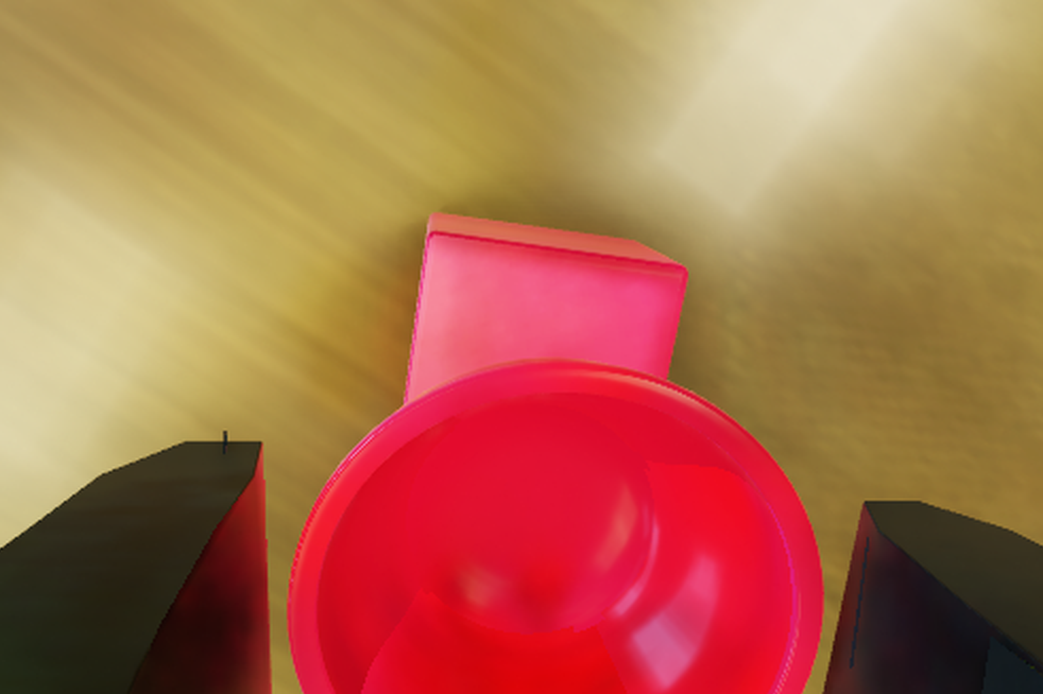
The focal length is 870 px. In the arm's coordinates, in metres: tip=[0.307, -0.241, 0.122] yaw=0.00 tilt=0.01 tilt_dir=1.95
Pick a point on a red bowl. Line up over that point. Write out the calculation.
Red bowl: at (636, 535)
Spot straight below the gripper: (522, 518)
Error right in the picture ≈ 0.013 m
Error up in the picture ≈ -0.001 m
Picture right, in the arm's axes = (cos(yaw), sin(yaw)) = (cos(0.00), sin(0.00)) = (1.000, 0.000)
Picture up, in the arm's axes = (-sin(yaw), cos(yaw)) = (0.000, 1.000)
Move = error right × picture right + error up × picture up = 0.013 × (1.000, 0.000) + (-0.001) × (0.000, 1.000) = (0.013, -0.001) m
New position = tip + move = (0.307, -0.241) + (0.013, -0.001) = (0.320, -0.242) m
Length of the move = √(0.013² + (-0.001)²) = 0.013 m
Lined up before moving (within 0.02 m)? 0.013 < 0.02, so yes
